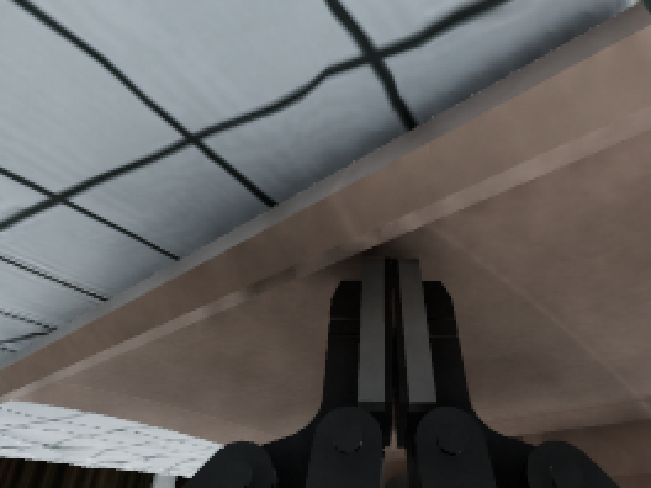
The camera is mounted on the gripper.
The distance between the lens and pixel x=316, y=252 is 9 cm.
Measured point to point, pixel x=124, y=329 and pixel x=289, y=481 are 7 cm apart.
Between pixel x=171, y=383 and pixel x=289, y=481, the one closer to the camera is pixel x=289, y=481.
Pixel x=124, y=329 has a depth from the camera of 13 cm.
